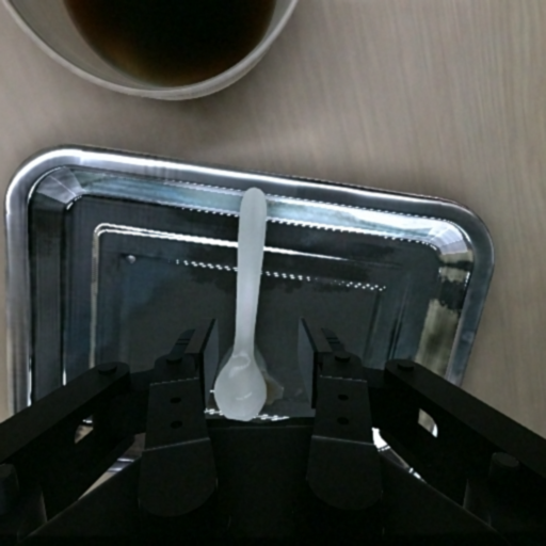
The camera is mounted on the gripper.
Is the white spoon at (237, 395) less than 13 centimetres from the camera? Reply YES or NO.
Answer: NO.
Tell me how far into the scene the spot at pixel (317, 249) sits, measured from the camera. Report lengths in centimeters.
Answer: Approx. 20.5 centimetres.
How far is the spot at pixel (300, 194) from me, looking through this camera in centimeters?
Answer: Approx. 18.3 centimetres.
Tell me the distance from the camera to the spot at pixel (431, 358). Report lengths in centimeters.
Answer: Approx. 21.5 centimetres.
Depth to the spot at pixel (374, 426), please. Report lengths in centimeters.
Answer: Approx. 10.9 centimetres.
